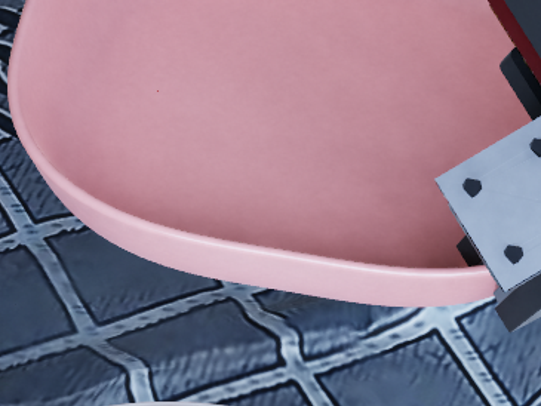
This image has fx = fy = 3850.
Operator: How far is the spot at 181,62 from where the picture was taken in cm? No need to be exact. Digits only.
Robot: 93
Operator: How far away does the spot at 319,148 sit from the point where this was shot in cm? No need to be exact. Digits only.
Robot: 91
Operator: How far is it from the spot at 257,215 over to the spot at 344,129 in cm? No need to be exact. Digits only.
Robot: 4
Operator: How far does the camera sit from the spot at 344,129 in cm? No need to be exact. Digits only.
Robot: 92
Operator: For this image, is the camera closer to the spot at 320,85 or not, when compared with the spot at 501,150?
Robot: No.
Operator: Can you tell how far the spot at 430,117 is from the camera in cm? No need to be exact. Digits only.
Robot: 92
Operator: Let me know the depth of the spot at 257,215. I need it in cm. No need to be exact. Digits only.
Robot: 89
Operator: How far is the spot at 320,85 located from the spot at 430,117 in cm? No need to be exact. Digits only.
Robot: 3
